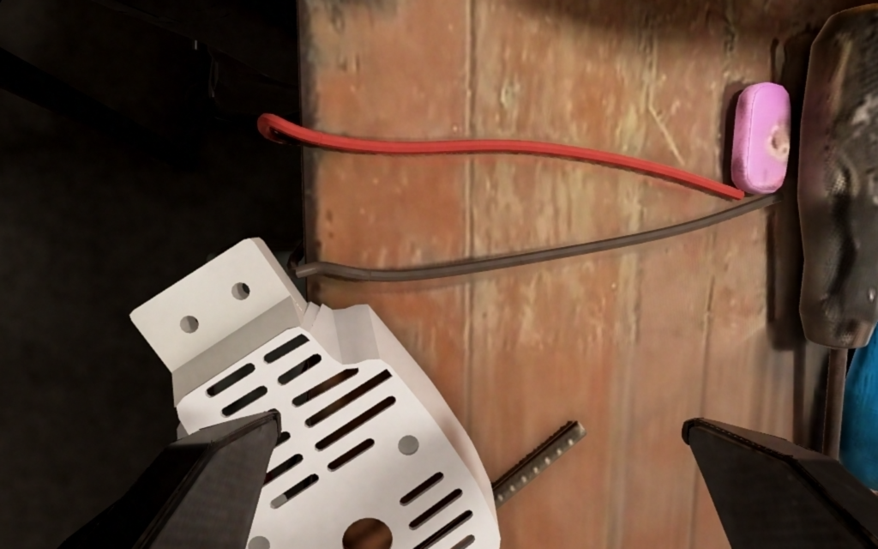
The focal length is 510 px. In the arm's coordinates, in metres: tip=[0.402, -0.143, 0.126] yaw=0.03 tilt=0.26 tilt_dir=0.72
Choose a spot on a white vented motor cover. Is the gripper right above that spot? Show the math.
White vented motor cover: pixel (351, 493)
Going straight down, the gripper lands at: (425, 337)
Offset right in the picture ≈ -0.025 m
Offset up in the picture ≈ -0.037 m
Picture right, in the arm's axes = (cos(yaw), sin(yaw)) = (cos(0.03), sin(0.03)) = (1.000, 0.030)
Picture up, in the arm's axes = (-sin(yaw), cos(yaw)) = (-0.030, 1.000)
Move = offset right · picture right + offset up · picture up = -0.025 · (1.000, 0.030) + (-0.037) · (-0.030, 1.000) = (-0.024, -0.038) m
Target = tip + move = (0.402, -0.143) + (-0.024, -0.038) = (0.378, -0.181) m
Distance to move = √((-0.024)² + (-0.038)²) = 0.045 m
Lined up (within 0.02 m)? 0.045 ≥ 0.02, so no
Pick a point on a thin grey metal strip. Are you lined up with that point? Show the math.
Thin grey metal strip: pixel (549, 455)
Going straight down, the gripper lands at: (425, 337)
Offset right in the picture ≈ 0.044 m
Offset up in the picture ≈ -0.041 m
Picture right, in the arm's axes = (cos(yaw), sin(yaw)) = (cos(0.03), sin(0.03)) = (1.000, 0.030)
Picture up, in the arm's axes = (-sin(yaw), cos(yaw)) = (-0.030, 1.000)
Move = offset right · picture right + offset up · picture up = 0.044 · (1.000, 0.030) + (-0.041) · (-0.030, 1.000) = (0.045, -0.040) m
Target = tip + move = (0.402, -0.143) + (0.045, -0.040) = (0.447, -0.183) m
Distance to move = √(0.045² + (-0.040)²) = 0.060 m
Lined up (within 0.02 m)? 0.060 ≥ 0.02, so no
